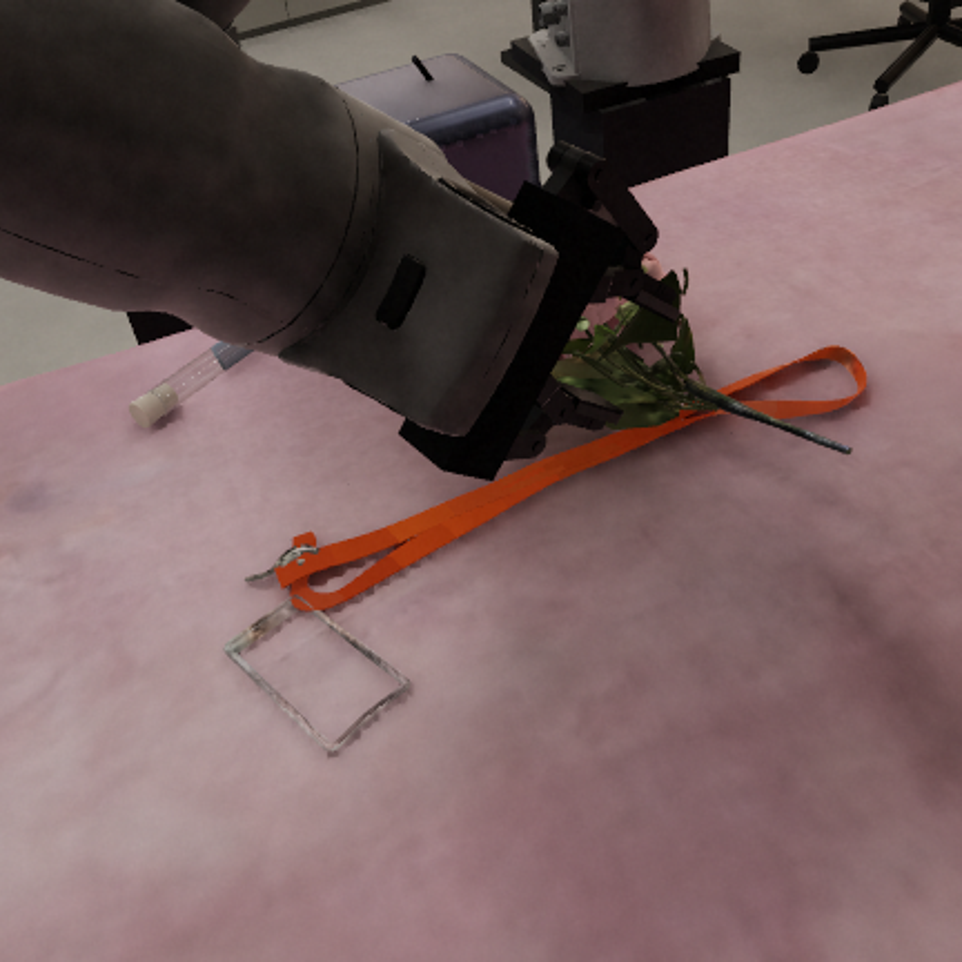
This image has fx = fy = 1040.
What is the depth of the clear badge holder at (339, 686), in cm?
54.0
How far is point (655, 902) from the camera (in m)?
0.407
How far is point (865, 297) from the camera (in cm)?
70.7
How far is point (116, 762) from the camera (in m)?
0.500
